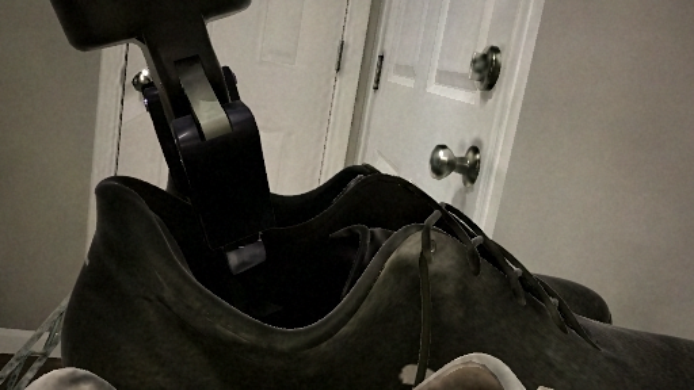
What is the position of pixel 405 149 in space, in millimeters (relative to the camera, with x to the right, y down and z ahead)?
(125, -96, 1339)

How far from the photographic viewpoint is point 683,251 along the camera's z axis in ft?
1.541

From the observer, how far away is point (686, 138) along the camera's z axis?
0.483 metres

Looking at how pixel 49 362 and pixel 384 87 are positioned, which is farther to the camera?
pixel 49 362

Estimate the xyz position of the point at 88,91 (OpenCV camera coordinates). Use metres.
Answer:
(-0.743, -0.299, 1.821)

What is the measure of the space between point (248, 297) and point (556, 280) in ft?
0.764

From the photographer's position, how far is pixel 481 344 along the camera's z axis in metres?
0.230

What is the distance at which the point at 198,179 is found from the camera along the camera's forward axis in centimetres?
21.4

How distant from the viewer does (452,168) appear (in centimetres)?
90.9

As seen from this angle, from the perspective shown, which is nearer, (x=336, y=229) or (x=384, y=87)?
(x=336, y=229)

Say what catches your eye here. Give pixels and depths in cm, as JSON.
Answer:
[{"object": "metal wire shoe rack", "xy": [53, 317], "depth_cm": 37.9}]

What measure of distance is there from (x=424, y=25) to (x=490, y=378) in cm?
127.6

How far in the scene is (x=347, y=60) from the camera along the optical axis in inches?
74.24

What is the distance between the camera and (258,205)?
0.236m

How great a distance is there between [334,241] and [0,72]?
1826mm

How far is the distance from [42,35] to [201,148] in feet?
5.948

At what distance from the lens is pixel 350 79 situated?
1.896 m

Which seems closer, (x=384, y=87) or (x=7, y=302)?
(x=384, y=87)
